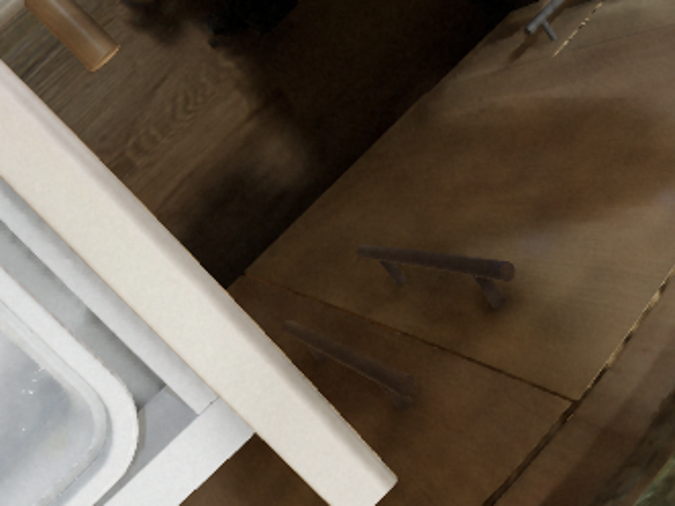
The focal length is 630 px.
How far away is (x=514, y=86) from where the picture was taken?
707mm

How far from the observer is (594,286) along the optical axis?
0.34 meters

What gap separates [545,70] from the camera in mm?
679

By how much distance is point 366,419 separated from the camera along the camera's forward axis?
0.39 metres

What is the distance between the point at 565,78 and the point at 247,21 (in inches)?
18.59

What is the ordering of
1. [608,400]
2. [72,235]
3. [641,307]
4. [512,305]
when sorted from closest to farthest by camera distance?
[72,235], [608,400], [641,307], [512,305]

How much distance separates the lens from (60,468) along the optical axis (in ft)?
0.55

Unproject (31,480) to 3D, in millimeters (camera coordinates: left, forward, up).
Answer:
(92, 168, -70)

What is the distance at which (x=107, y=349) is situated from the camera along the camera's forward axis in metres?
0.20

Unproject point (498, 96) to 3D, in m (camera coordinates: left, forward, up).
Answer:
(-0.193, 0.719, 0.182)

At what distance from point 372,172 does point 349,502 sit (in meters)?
0.69

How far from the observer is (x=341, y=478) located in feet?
0.51

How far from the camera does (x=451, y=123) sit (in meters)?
0.76

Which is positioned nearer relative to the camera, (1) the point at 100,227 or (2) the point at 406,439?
(1) the point at 100,227

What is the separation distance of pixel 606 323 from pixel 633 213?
0.09 meters

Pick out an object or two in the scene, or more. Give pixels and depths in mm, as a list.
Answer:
- cabinet door (553,245): 407 mm

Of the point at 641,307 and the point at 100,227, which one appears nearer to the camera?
the point at 100,227

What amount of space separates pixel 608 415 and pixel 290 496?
0.657 ft
